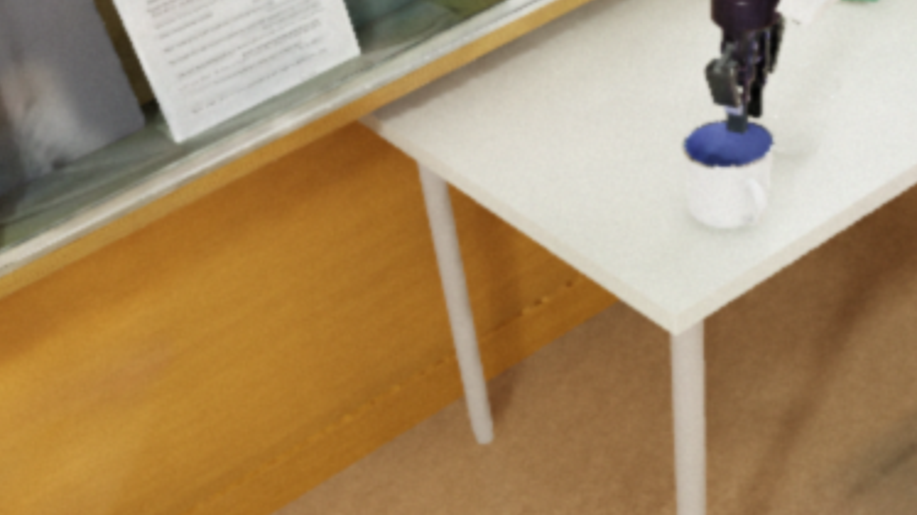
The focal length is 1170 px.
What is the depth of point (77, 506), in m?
1.941
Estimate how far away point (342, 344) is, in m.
2.089
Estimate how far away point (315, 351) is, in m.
2.062
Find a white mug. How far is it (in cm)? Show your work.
Location: (726, 190)
Edge pixels: (687, 174), (769, 174)
Size in pixels = 769 - 687 = 82 px
Physical size ≈ 8.9 cm
Depth = focal length × physical size / size in pixels = 1170 × 8.9 / 82 = 127.0 cm
